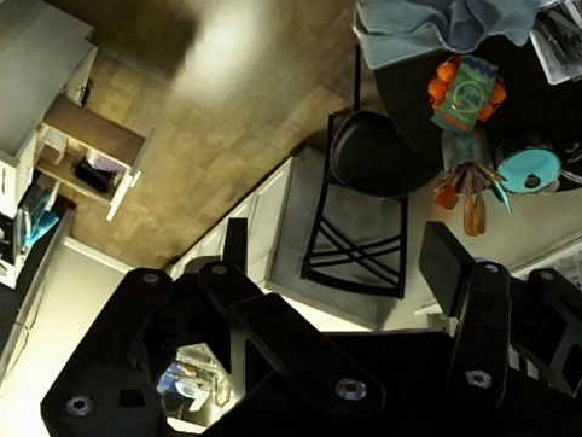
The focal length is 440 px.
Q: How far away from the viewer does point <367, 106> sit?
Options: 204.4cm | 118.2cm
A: 204.4cm
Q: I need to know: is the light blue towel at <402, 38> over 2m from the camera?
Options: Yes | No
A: No
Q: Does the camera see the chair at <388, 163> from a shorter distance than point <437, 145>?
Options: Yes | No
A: No
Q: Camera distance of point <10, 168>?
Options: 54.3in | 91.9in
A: 54.3in
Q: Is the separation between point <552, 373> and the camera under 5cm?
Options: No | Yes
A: No
